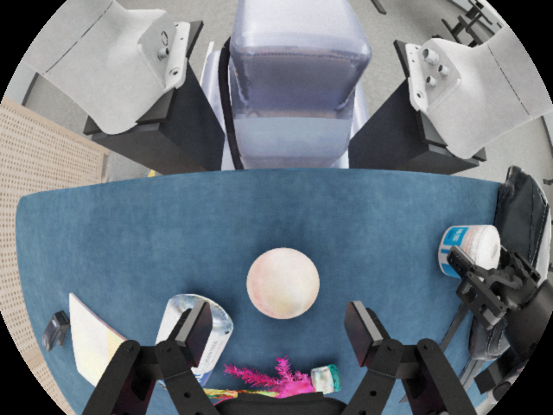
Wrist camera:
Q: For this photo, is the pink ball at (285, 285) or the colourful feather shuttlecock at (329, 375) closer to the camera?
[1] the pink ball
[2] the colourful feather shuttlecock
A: 1
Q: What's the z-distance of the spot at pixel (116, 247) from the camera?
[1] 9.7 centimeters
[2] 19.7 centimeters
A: 2
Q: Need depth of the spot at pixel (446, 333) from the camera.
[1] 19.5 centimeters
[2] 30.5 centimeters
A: 1
